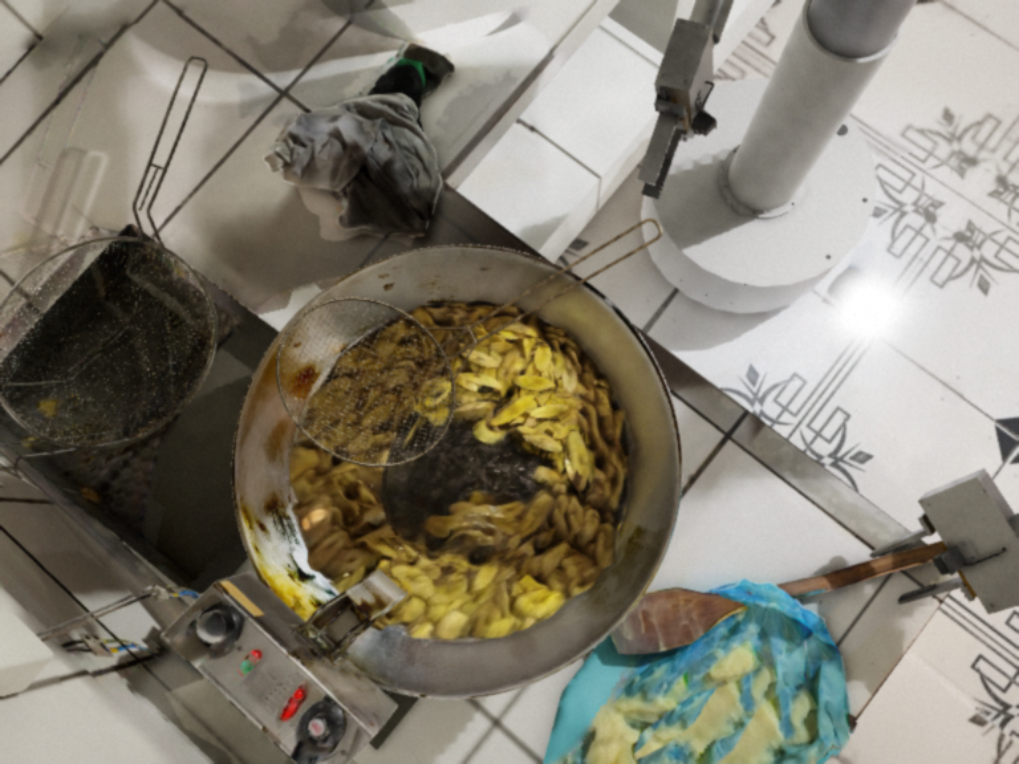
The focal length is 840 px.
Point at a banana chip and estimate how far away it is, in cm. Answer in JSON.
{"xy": [575, 442], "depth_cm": 113.2}
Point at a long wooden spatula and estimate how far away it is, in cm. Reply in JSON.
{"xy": [654, 614], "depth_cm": 121.1}
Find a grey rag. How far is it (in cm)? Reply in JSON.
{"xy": [405, 186], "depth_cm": 137.2}
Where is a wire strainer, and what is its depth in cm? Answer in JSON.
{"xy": [13, 289], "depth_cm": 127.3}
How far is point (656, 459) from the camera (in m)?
1.10
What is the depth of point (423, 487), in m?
1.15
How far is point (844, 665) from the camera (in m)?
1.22
